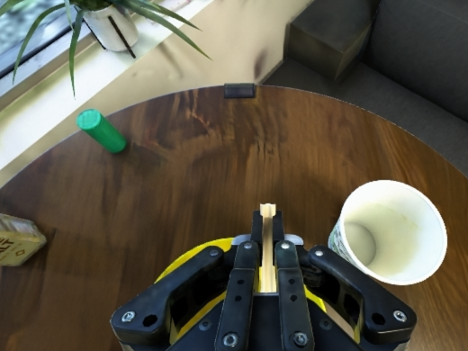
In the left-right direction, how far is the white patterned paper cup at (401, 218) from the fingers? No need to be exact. Roughly 13 centimeters to the right for the white patterned paper cup at (401, 218).
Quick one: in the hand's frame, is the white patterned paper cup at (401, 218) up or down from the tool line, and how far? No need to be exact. In gripper coordinates, the vertical correction needed to align with the white patterned paper cup at (401, 218) is 4 centimeters down.
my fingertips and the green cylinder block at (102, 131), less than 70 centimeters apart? yep
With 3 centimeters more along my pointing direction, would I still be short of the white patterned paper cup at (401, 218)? yep
